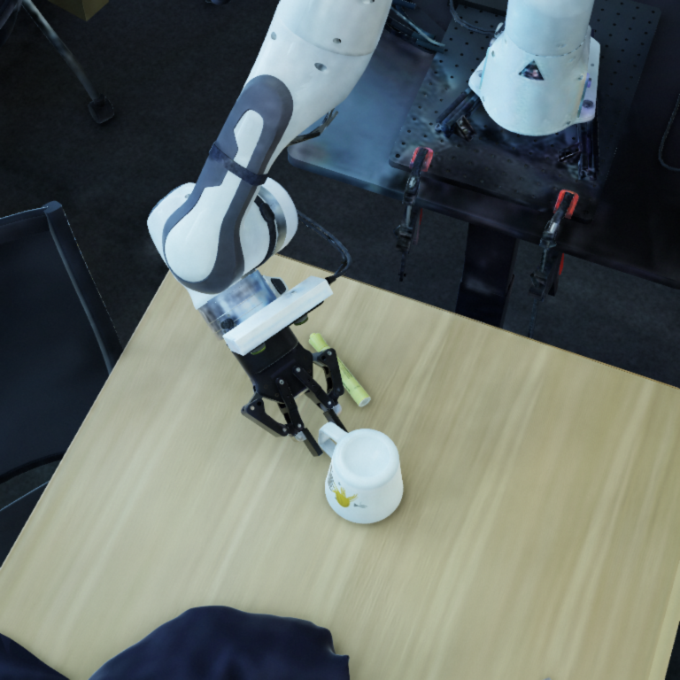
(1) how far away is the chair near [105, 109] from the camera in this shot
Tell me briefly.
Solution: Roughly 2.74 metres.
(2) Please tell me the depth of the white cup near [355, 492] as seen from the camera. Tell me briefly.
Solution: I'd say 1.44 metres.
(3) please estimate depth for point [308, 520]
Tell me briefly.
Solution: Around 1.50 metres.
